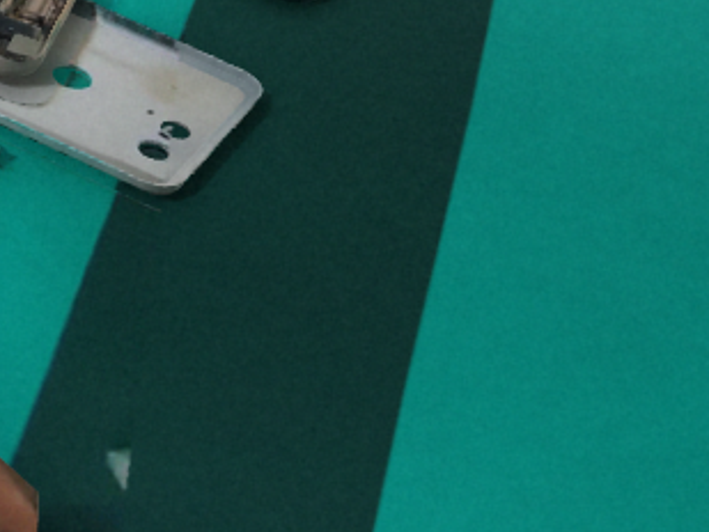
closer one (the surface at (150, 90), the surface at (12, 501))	surface at (12, 501)
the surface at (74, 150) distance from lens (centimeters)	71.5
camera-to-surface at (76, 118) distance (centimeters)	73.5
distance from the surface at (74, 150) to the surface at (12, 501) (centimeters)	18.2
